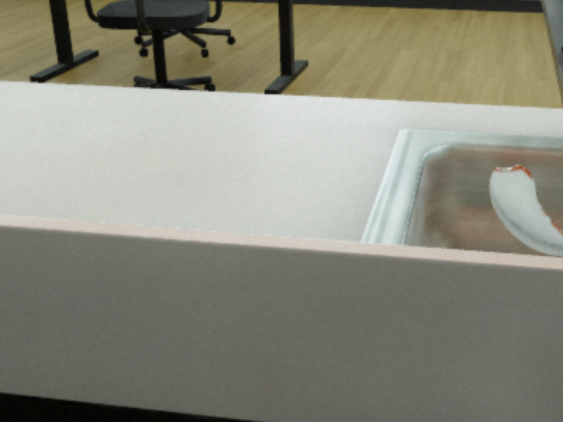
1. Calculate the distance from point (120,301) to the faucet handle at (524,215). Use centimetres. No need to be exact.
about 24 centimeters
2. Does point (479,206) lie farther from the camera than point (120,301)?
yes
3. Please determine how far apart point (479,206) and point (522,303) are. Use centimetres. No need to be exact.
about 49 centimeters
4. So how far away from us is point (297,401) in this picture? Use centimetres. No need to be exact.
about 43 centimeters
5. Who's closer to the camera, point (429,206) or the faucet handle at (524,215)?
the faucet handle at (524,215)
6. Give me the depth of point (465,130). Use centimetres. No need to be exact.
about 87 centimeters
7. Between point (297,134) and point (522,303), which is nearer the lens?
point (522,303)
